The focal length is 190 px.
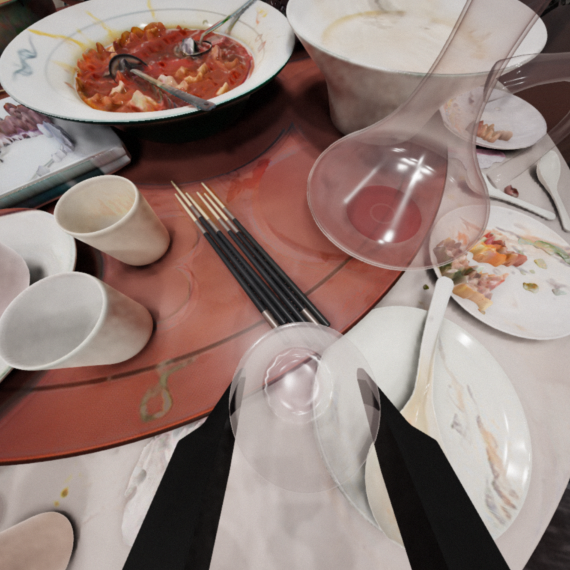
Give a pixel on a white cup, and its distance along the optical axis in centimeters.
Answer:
[46,334], 16.6 centimeters

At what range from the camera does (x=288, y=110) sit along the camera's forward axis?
368 mm

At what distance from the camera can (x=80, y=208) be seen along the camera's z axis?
206 mm

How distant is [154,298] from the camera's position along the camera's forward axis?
223mm

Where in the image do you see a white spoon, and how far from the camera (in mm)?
[550, 173], 345 mm

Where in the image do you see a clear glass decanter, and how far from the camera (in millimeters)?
(391, 170), 170 millimeters

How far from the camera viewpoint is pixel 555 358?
225mm

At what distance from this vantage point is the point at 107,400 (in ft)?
0.595

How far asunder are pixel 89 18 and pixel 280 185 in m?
0.420

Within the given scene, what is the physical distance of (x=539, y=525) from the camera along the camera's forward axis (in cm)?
16.5

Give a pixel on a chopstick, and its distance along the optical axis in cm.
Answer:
[271,295], 21.2 cm

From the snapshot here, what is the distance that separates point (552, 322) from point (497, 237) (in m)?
0.130

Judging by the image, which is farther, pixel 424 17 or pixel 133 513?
pixel 424 17

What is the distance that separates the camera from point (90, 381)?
0.620 ft

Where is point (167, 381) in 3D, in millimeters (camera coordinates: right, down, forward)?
(-113, 95, 187)

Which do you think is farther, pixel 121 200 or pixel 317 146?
pixel 317 146

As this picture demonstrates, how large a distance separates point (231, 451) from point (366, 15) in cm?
55.0

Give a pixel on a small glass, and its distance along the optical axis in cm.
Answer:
(294, 394), 11.9 cm

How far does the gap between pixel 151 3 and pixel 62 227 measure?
47.4 cm

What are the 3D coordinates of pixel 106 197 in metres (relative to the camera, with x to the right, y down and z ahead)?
(-0.189, -0.091, 0.218)

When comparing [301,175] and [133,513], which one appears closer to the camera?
[133,513]

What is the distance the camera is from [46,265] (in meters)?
0.225
